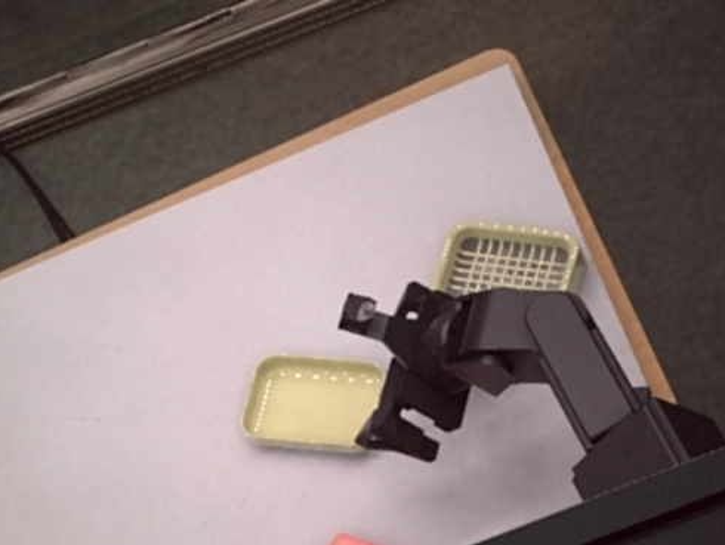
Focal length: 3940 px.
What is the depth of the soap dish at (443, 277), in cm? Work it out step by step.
Real size ≈ 12.9 cm
Edge pixels: (439, 256), (587, 259)
Apparent size = √((587 − 439)² + (259 − 256)²) = 148 px
Depth = focal length × real size / apparent size = 3940 × 12.9 / 148 = 343.4 cm
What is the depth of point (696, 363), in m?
4.123
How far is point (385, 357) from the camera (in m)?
3.448
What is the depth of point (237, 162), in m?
4.417
